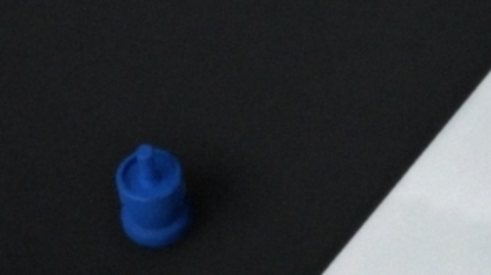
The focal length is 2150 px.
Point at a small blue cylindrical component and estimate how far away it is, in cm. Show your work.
Pixel: (139, 181)
Edge pixels: (120, 200), (185, 191)
Apparent span = √((185 − 120)² + (200 − 191)²) = 66 px
Real span ≈ 1.3 cm
Distance from the camera = focal length × real span / apparent span = 2150 × 1.3 / 66 = 42.3 cm
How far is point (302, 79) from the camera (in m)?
0.460
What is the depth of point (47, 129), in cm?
45.2
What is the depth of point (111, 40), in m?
0.468
